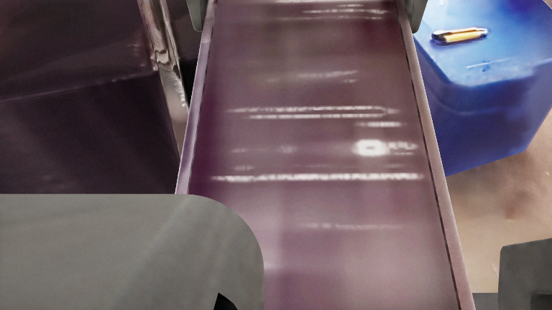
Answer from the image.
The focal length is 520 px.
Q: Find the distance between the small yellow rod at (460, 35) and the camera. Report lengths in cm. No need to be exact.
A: Somewhere near 141 cm.
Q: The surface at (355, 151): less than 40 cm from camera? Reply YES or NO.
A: YES
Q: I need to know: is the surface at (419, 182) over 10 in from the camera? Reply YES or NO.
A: NO
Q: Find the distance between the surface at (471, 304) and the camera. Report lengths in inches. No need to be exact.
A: I'd estimate 5 in.
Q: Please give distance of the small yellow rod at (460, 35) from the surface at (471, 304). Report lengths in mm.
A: Just about 1407 mm.
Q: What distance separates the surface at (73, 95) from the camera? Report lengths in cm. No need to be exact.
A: Looks like 26 cm.
